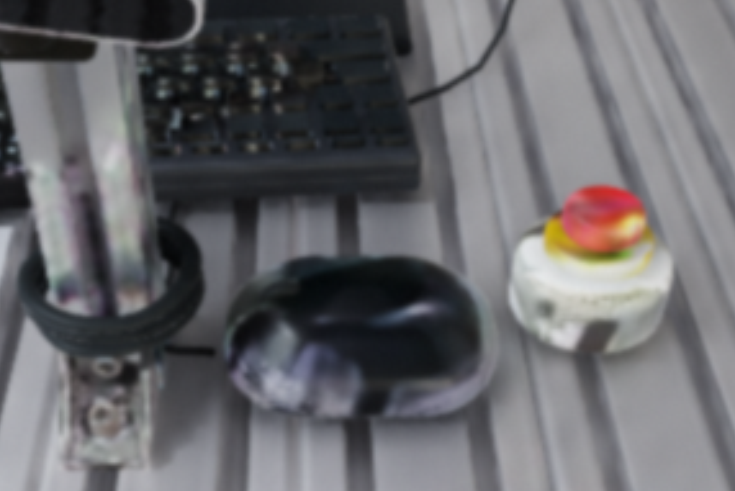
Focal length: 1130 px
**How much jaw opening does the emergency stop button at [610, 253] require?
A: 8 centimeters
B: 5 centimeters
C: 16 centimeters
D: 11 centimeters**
B

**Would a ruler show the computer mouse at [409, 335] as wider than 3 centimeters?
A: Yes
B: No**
A

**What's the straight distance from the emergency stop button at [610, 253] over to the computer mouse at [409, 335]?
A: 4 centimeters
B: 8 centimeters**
B

